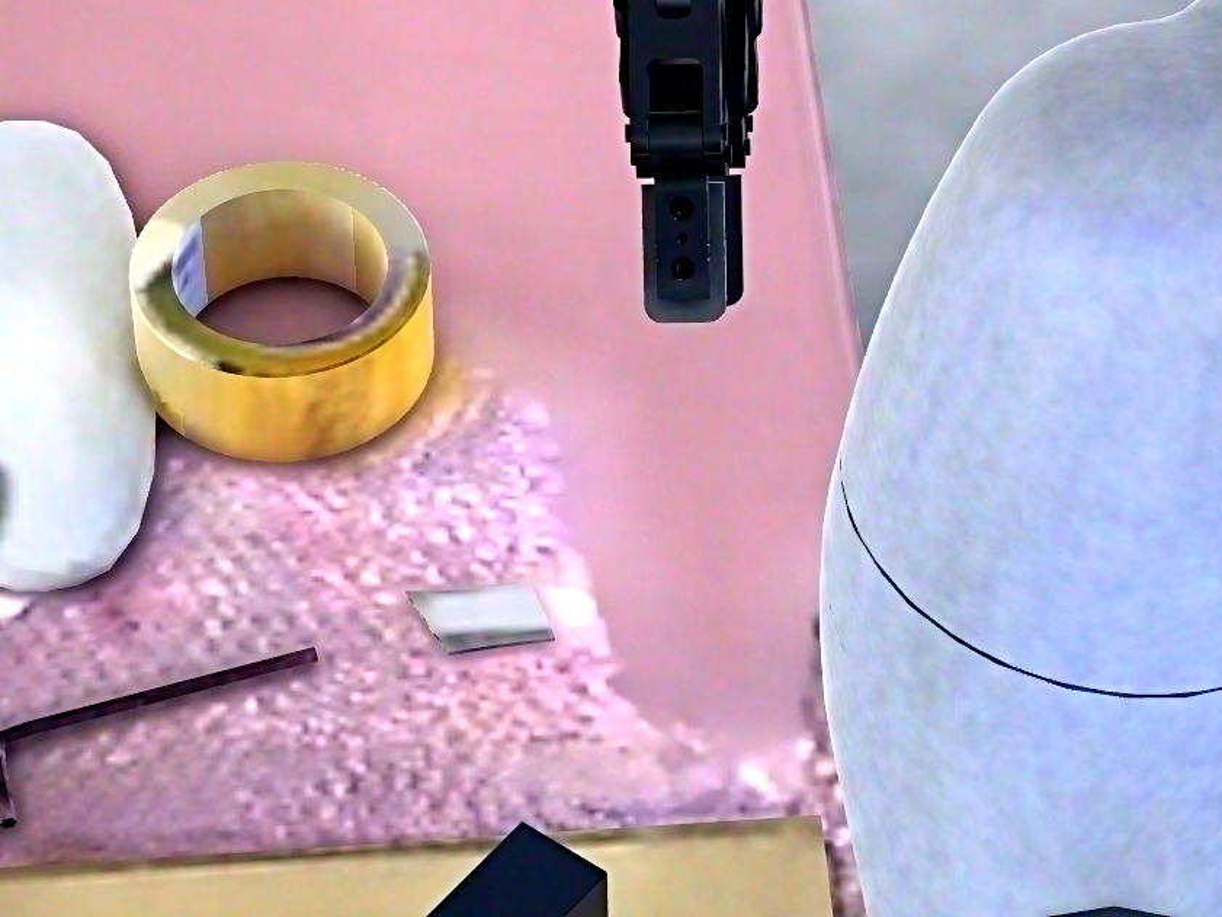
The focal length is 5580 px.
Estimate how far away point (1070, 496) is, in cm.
108.3
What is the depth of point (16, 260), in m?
2.016
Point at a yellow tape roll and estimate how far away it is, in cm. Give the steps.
Pixel: (253, 212)
Edges: (132, 318), (431, 305)
Size in pixels = sqrt((431 - 132)**2 + (318 - 305)**2) = 299 px
True size ~ 10.5 cm
Depth = focal length * true size / size in pixels = 5580 * 10.5 / 299 = 196.0 cm
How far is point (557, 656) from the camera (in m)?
1.911
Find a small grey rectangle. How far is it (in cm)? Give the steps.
Pixel: (509, 612)
Edges: (425, 622), (546, 615)
Size in pixels = sqrt((546 - 425)**2 + (622 - 615)**2) = 121 px
True size ~ 4.1 cm
Depth = focal length * true size / size in pixels = 5580 * 4.1 / 121 = 189.1 cm
